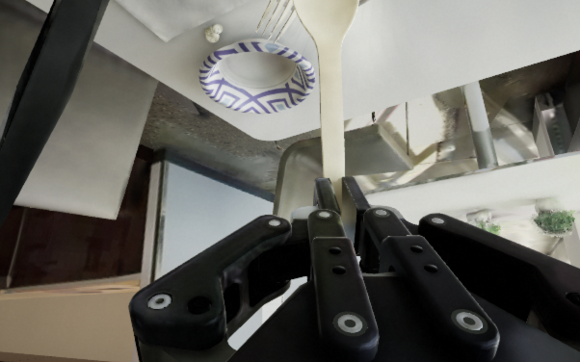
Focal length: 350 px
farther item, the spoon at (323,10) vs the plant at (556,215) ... The plant
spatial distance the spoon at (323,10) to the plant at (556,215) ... 49.0 inches
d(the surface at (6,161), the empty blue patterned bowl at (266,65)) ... 18.0 inches
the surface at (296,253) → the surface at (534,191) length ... 47.9 inches
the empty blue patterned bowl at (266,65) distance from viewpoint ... 18.8 inches
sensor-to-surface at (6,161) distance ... 1.8 inches
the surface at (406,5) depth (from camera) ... 15.3 inches
